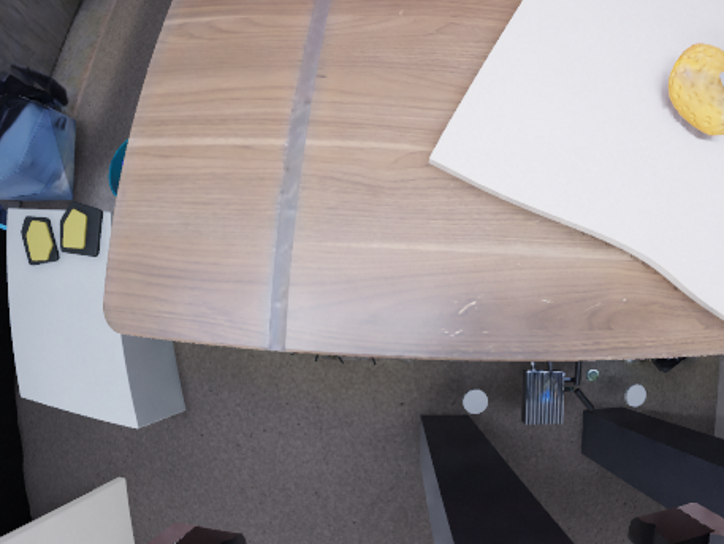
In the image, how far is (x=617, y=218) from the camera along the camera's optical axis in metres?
0.42

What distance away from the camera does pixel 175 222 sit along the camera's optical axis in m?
0.48

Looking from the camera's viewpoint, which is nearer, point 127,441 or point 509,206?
point 509,206

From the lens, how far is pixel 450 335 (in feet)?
1.46

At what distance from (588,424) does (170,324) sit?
119.0cm

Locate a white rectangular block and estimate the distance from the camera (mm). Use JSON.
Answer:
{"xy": [105, 387], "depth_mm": 1058}

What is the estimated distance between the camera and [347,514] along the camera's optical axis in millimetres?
1258

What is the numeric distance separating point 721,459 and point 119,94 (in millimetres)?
2064

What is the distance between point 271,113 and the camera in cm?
48.6

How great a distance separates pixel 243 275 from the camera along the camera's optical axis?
468 mm

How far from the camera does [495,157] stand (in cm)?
44.7

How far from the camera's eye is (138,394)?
1.09 meters

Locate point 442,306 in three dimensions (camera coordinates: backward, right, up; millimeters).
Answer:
(-448, 80, -35)

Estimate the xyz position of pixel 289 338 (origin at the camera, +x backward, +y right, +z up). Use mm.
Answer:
(-457, -74, -67)

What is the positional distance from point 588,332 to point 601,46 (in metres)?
0.35

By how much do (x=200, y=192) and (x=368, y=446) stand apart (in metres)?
1.01

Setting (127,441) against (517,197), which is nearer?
(517,197)

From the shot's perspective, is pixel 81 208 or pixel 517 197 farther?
pixel 81 208
